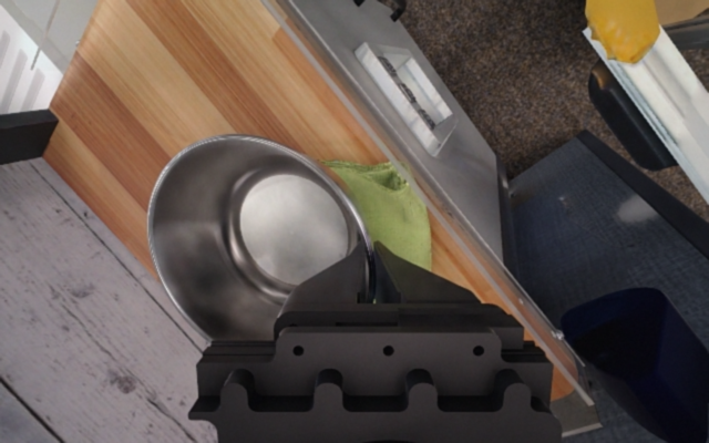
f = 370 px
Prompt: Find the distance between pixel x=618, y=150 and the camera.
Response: Roughly 63.2 centimetres from the viewpoint.

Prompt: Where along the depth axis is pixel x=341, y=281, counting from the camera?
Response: 11.6 centimetres or so.

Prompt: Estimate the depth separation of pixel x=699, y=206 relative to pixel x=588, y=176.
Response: The gap is 12.0 centimetres.

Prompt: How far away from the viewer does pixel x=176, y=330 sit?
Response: About 31.8 centimetres.

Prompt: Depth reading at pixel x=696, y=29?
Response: 30.4 centimetres, roughly.

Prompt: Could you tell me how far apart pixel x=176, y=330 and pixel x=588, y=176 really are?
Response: About 53.0 centimetres.

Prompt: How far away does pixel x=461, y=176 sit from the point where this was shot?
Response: Maybe 36.6 centimetres.

